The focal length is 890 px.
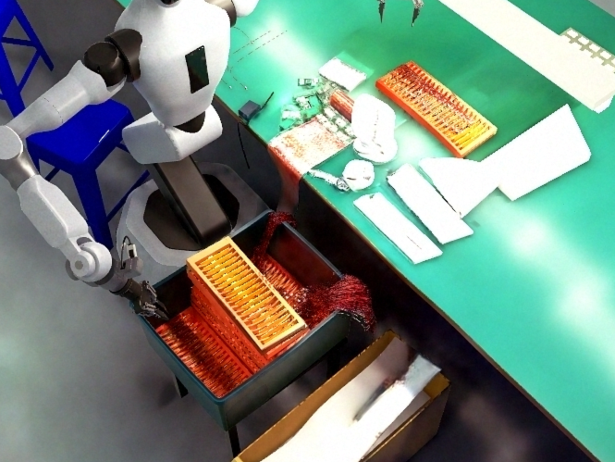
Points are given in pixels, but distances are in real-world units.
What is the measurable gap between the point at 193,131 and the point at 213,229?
1.605ft

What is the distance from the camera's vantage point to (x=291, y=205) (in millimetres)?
2775

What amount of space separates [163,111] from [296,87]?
1.716 ft

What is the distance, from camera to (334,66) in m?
2.85

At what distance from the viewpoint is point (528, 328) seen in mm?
2335

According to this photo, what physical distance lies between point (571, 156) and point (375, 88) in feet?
2.03

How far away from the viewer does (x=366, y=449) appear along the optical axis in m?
2.66

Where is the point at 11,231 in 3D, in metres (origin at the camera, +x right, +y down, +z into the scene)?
(-1.165, 0.000, 3.453)

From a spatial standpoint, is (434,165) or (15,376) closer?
(434,165)

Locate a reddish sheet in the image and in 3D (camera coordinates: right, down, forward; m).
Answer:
(295, 141), at (-0.036, -0.269, 2.683)

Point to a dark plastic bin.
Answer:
(326, 337)

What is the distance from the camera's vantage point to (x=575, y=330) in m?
2.33

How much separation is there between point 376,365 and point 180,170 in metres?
0.91

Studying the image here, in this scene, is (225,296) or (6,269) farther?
(6,269)

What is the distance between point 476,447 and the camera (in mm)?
2956

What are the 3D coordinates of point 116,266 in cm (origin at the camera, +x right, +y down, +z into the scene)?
(-46.1, 8.5, 212.8)

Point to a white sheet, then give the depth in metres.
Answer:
(345, 424), 2.706 metres

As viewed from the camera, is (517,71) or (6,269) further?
(6,269)

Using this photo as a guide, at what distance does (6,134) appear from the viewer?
209.5 centimetres

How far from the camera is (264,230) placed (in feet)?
9.17
